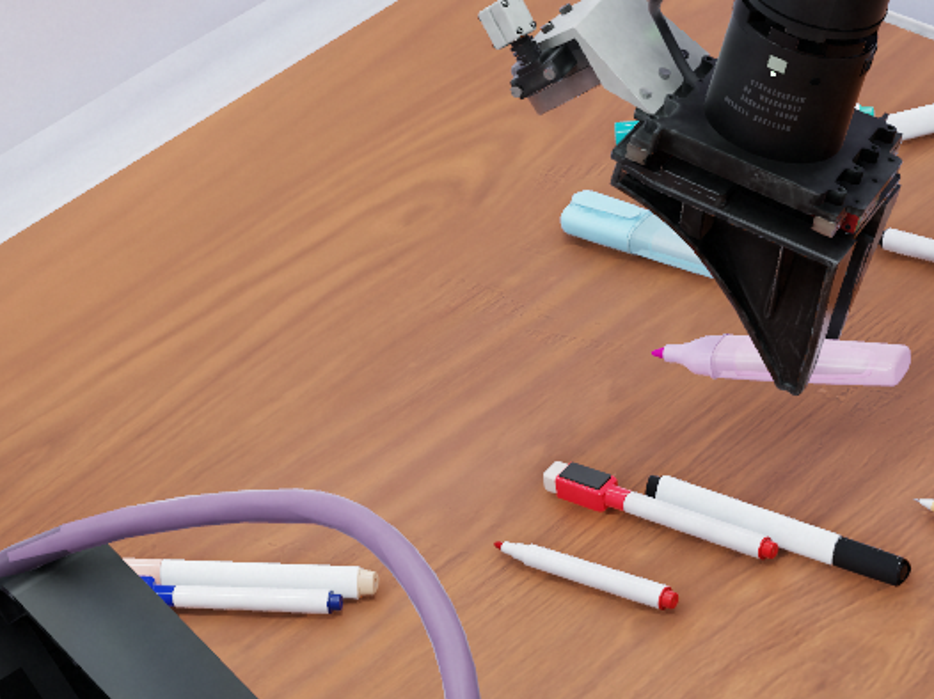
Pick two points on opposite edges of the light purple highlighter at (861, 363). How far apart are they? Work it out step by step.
True span ≈ 3.6 cm
Endpoints: (818, 361), (908, 367)
Span in the image = √((908 - 818)² + (367 - 361)²) = 90 px
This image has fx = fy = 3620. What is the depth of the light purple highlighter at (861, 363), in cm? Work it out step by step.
Depth = focal length · true span / span in the image = 3620 · 3.6 / 90 = 144.8 cm
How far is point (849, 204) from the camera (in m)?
1.41
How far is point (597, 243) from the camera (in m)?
1.68
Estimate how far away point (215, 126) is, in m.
1.81
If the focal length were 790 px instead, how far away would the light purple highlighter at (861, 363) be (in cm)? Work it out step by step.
Depth = focal length · true span / span in the image = 790 · 3.6 / 90 = 31.6 cm
